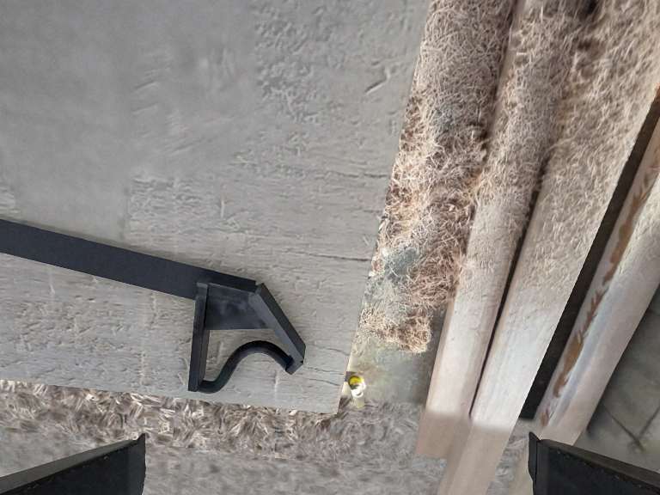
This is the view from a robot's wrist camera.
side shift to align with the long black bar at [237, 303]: left 6.9 centimetres
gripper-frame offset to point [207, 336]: left 10.0 centimetres, then down 2.2 centimetres, then forward 17.8 centimetres
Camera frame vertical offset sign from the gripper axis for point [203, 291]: up
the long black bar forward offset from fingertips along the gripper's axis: 15.7 centimetres
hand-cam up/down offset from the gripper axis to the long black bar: up 0.8 centimetres
